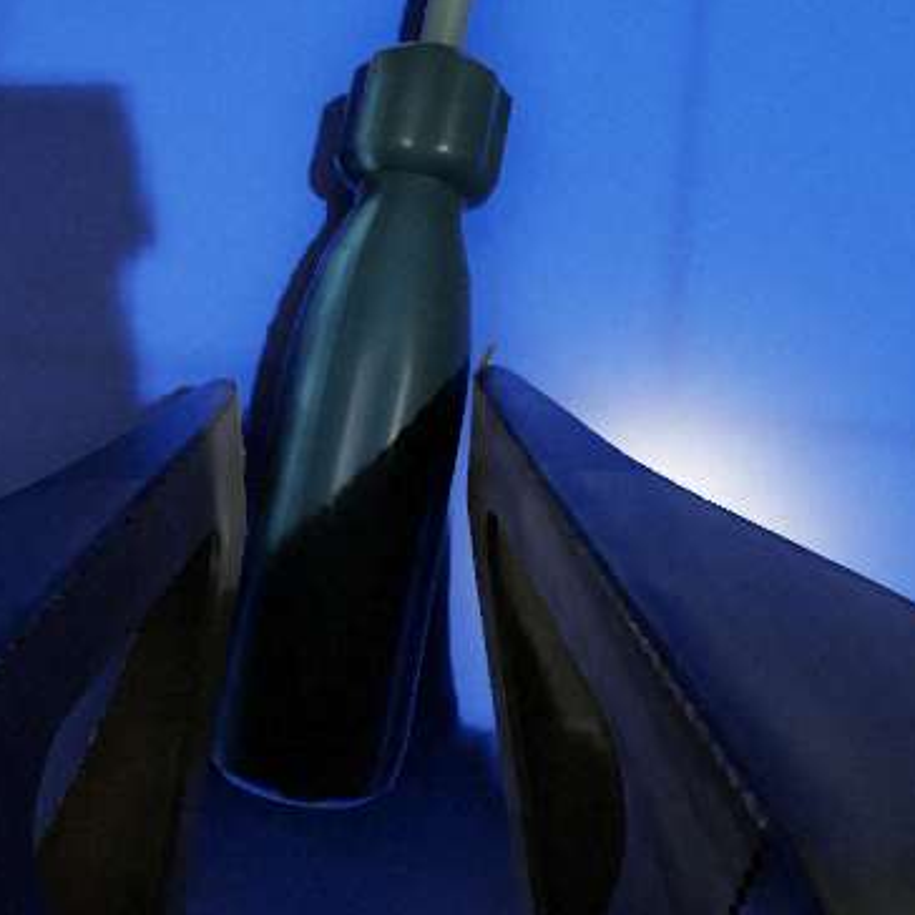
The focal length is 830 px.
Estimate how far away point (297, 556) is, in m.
0.09
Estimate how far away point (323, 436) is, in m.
0.09
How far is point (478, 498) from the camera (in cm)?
8.8
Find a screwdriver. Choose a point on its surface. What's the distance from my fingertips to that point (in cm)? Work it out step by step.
Where the fingertips would meet: at (357, 415), depth ≈ 10.0 cm
Screwdriver: at (330, 702), depth ≈ 8.7 cm
Forward = object depth − fingertip depth = 8.7 − 10.0 = -1.3 cm
Right of the fingertips ≈ -0.2 cm
Down from the fingertips ≈ 2.9 cm
Distance = √(forward² + right² + down²) = √((-1.3)² + (-0.2)² + 2.9²) = 3.2 cm
